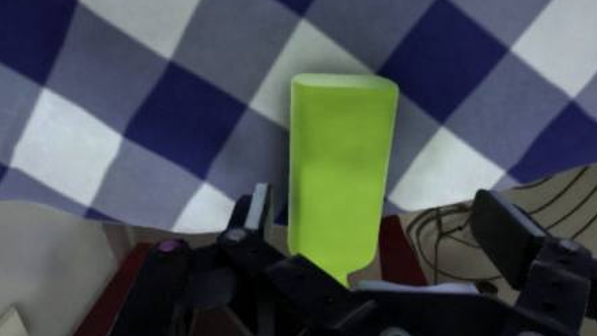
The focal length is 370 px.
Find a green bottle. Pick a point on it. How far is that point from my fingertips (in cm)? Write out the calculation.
Where the fingertips would meet: pixel (369, 191), depth: about 16.8 cm
Green bottle: pixel (336, 151), depth: about 14.2 cm
Forward = object depth - fingertip depth = 14.2 - 16.8 = -2.6 cm
Right of the fingertips: about -1.7 cm
Down from the fingertips: about -1.8 cm
Distance = sqrt(forward^2 + right^2 + down^2) = sqrt((-2.6)^2 + (-1.7)^2 + (-1.8)^2) = 3.6 cm
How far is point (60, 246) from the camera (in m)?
0.77
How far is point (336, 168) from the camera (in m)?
0.14
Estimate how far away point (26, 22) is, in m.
0.15
